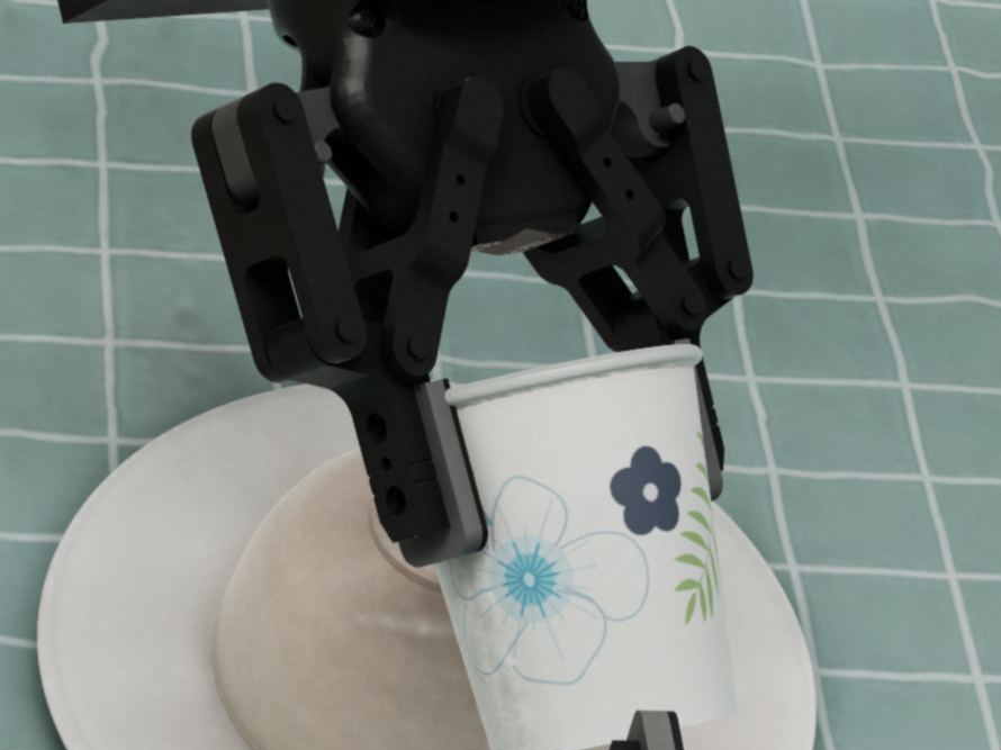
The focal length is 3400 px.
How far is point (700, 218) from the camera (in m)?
0.787
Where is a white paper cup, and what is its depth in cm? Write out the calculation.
Position in the image: (618, 544)
Edge pixels: (558, 363), (596, 746)
Span in the image = sqrt((596 - 558)^2 + (746 - 363)^2) = 385 px
Actual span ≈ 8.2 cm
Depth = focal length * actual span / span in the image = 3400 * 8.2 / 385 = 72.4 cm
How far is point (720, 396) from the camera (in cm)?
100.2
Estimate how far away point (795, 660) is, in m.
0.913
